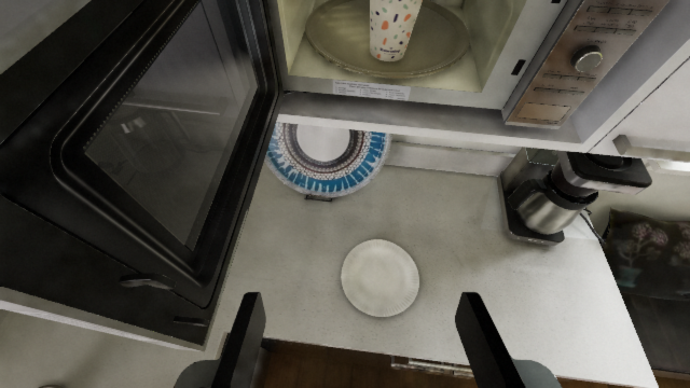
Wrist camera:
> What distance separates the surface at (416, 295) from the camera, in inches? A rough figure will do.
About 33 in.
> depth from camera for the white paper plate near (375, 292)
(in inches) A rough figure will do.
About 33 in.
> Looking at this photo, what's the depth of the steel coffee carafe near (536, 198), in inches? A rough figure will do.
About 34 in.
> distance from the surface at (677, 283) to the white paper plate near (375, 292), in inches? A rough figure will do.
About 50 in.
